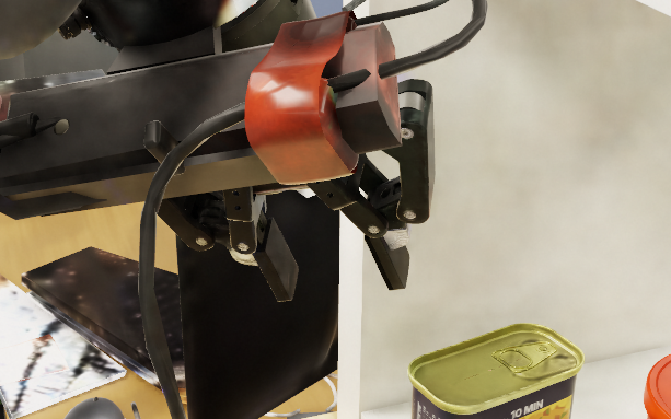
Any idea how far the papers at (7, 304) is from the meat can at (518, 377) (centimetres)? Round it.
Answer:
101 cm
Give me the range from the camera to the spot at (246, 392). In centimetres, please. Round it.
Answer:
106 cm
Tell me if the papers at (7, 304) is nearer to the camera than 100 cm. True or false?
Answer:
false
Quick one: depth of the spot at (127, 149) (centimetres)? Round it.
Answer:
40 cm
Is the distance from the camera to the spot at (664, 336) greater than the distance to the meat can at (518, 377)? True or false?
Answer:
true
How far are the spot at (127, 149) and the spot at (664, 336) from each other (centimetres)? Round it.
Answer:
56 cm
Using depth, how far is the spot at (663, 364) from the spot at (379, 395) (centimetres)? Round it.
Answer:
21 cm
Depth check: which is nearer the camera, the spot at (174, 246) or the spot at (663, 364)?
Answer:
the spot at (663, 364)
